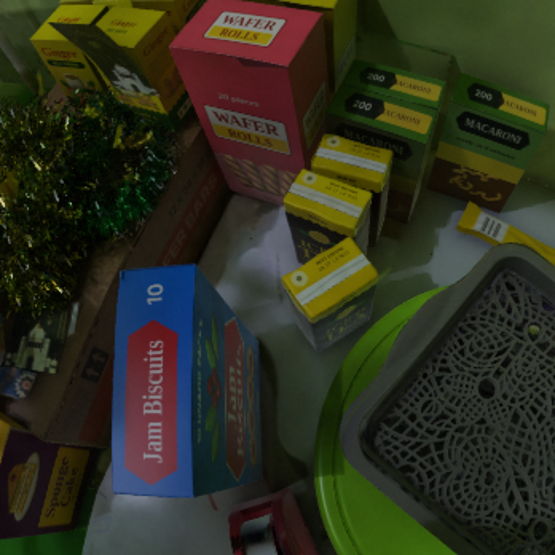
What depth does the camera see the spot at (118, 421) at? In centimeters, please. Roughly is fine. Tell me briefly. Looks like 26 cm.
closest to cam between the gray container located at (407, 356) and the macaroni box located at (477, 131)? Tell me briefly. Looks like the gray container.
Along the viewing direction, how far away is the spot at (109, 279)? In centimeters, please. Roughly is fine. Tell me briefly. I'd estimate 40 cm.
What's the depth of the blue box located at (182, 375) in this frame? In centimeters, please. Roughly is fine. Tell me briefly. I'd estimate 26 cm.
Distance of the spot at (275, 136) from the lens? In centimeters, please. Roughly is fine. Tell me briefly. It's 40 cm away.
Quick one: depth of the spot at (114, 123)? In centimeters, please. Roughly is fine. Tell me briefly. Estimated at 43 cm.
how far away is the spot at (302, 90) from the camera in this shot
In centimeters, please. Roughly is fine. Tell me briefly. 35 cm or so.
Taking the spot at (155, 292) as the reference, how far behind it is the spot at (386, 107) in depth? In centimeters, please. Roughly is fine. Tell me briefly. It's 10 cm deeper.
